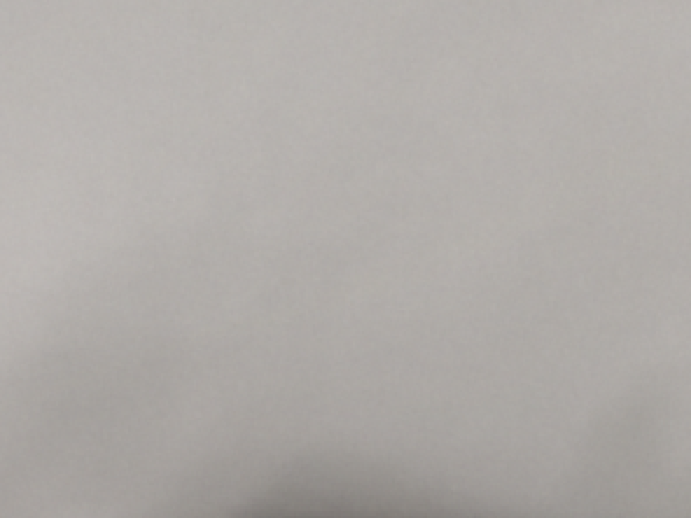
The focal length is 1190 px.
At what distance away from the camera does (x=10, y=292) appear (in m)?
0.14

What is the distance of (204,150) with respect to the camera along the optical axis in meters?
0.15

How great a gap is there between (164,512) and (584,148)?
66 millimetres

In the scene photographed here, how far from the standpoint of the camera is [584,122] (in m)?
0.15

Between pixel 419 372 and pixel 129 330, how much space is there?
0.04m

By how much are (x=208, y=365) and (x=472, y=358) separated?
3.1 cm

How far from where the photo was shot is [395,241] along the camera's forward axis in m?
0.14

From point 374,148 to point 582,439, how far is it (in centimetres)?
4.3

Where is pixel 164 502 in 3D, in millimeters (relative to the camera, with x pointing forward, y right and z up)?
(137, -21, -28)

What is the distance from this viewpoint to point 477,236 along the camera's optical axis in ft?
0.47

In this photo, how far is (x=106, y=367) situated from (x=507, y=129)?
5.6 centimetres

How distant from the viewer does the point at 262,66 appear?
14.8 cm

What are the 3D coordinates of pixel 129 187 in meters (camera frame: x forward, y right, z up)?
(0.145, -0.026, 0.009)

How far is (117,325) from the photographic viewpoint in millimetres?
142

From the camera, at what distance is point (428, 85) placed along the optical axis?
0.15 meters

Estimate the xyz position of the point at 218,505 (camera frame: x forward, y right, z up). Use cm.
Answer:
(13.7, -1.5, -2.9)

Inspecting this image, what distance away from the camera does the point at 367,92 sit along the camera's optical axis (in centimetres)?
14.8
